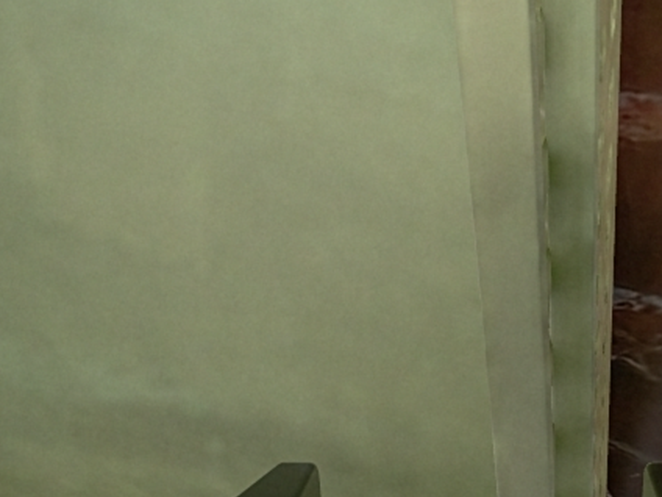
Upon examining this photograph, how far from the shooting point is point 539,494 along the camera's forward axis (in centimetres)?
9.2

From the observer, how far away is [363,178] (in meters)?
0.18

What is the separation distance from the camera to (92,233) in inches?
8.74

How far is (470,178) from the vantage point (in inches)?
2.89

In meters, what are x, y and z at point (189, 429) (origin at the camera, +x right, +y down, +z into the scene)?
(-0.034, 0.046, 0.254)

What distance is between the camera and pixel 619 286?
0.21 meters

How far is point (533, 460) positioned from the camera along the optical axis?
8.9cm

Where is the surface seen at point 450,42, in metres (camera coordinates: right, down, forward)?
(0.020, -0.034, 0.158)

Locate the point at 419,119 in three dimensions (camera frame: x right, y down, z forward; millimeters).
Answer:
(16, -23, 170)

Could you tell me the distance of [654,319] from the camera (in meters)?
0.22

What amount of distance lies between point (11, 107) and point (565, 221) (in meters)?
0.14

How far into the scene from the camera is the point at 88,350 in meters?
0.25

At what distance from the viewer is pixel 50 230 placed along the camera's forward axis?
227 millimetres
